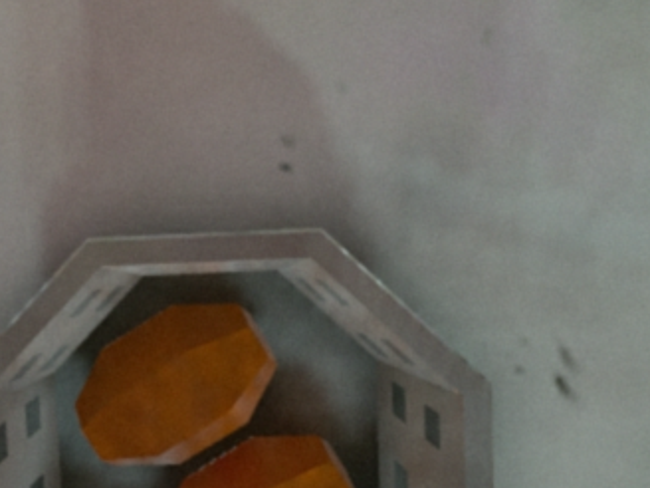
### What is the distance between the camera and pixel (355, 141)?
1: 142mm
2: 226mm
1

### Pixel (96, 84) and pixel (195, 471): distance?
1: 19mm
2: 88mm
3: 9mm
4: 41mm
4

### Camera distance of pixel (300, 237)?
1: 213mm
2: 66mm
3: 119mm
3

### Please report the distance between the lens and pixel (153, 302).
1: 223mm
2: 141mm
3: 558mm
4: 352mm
2

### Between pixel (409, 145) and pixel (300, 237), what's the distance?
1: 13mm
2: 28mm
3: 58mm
2

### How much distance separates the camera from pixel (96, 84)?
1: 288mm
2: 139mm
2

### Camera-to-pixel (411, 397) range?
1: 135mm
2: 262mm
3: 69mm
1

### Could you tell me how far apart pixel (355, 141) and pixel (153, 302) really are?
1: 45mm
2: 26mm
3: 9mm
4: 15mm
2

